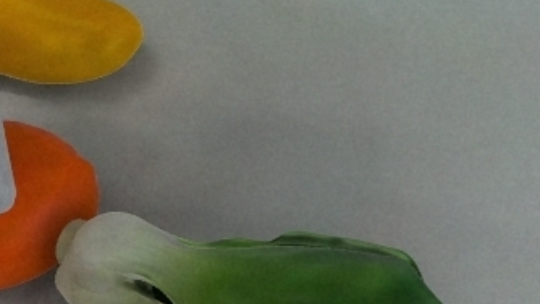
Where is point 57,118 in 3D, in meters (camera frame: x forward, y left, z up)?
(0.551, 0.105, 0.016)

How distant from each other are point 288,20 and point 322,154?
9.5cm

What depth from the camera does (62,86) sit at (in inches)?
22.25

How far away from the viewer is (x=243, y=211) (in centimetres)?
50.3

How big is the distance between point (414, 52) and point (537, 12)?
7.1 cm

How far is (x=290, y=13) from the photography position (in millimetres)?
584

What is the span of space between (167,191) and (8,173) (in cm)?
15.9

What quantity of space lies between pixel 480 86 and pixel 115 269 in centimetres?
20.8

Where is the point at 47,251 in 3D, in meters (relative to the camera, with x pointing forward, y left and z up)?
(0.472, 0.094, -0.042)

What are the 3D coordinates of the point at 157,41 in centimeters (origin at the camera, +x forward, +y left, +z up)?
(58.0, 5.9, 5.8)

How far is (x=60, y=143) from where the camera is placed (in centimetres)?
48.8

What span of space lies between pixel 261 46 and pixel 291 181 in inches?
3.64

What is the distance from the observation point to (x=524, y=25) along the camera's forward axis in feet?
1.845

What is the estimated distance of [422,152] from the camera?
0.514 meters

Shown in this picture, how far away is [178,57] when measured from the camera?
0.571 meters

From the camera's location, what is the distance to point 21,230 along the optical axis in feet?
1.519

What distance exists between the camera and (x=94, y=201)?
48.8 cm
